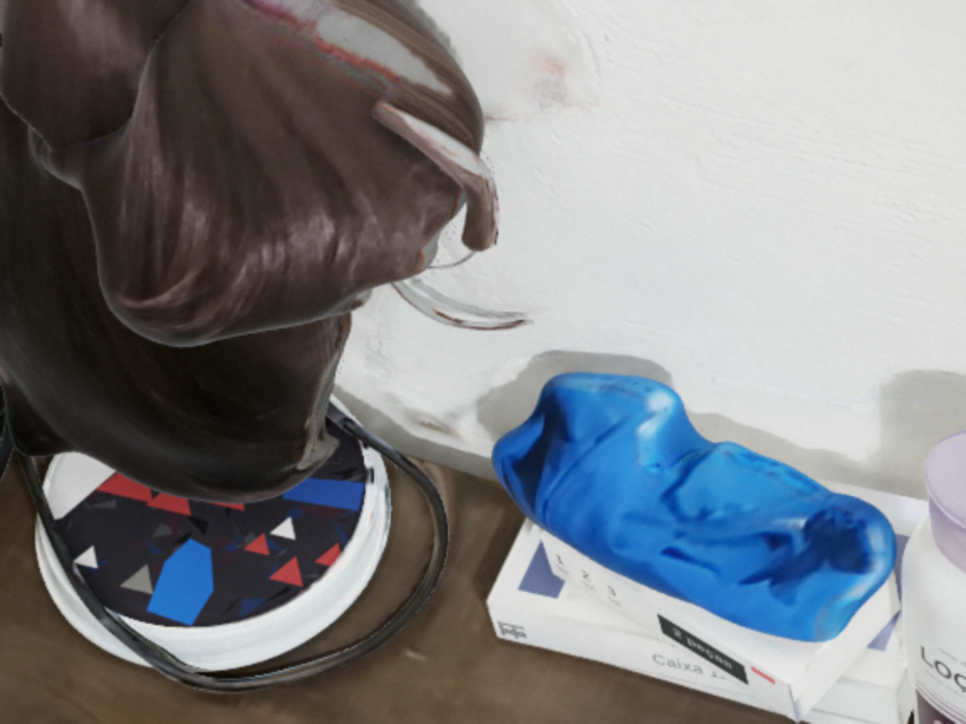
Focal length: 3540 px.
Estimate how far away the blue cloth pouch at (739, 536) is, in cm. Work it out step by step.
True size ≈ 15.8 cm
Edges: (531, 415), (860, 607)
Size in pixels = √((860 - 531)² + (607 - 415)²) = 381 px
Depth = focal length · true size / size in pixels = 3540 · 15.8 / 381 = 146.8 cm
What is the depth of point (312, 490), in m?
1.493
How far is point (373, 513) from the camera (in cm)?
148.9
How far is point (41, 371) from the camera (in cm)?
140.7
